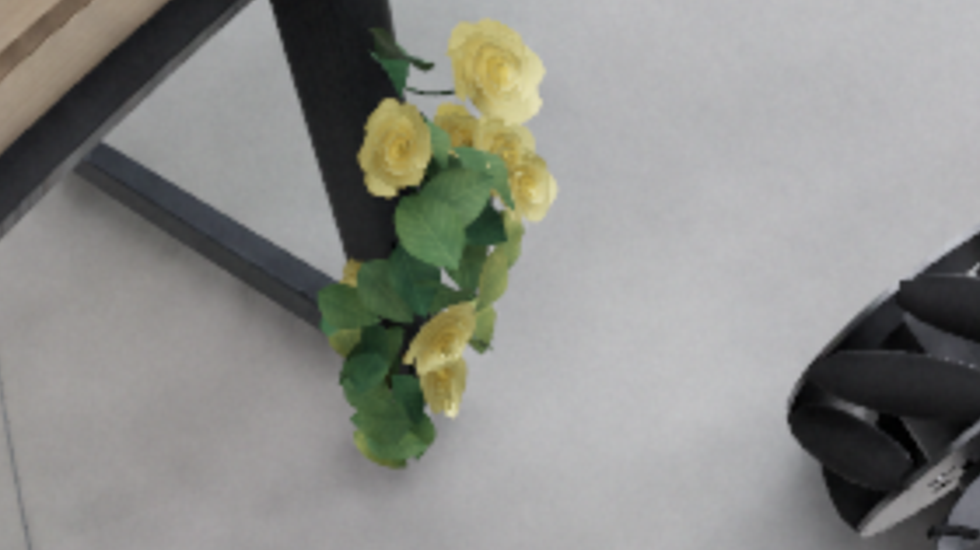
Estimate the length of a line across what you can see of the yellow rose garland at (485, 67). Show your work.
Physical size ≈ 3.0 cm
Endpoints: (452, 60), (541, 80)
Size in the image = √((541 − 452)² + (80 − 60)²) = 91 px
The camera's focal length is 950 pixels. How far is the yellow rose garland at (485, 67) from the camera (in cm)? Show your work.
Distance from the camera = focal length × physical size ÷ size in the image = 950 × 3.0 ÷ 91 = 31.3 cm
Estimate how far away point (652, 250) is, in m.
0.605
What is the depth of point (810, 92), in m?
0.655
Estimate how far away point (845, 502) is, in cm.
42.1
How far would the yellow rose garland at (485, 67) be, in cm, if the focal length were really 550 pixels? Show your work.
Distance from the camera = focal length × physical size ÷ size in the image = 550 × 3.0 ÷ 91 = 18.1 cm
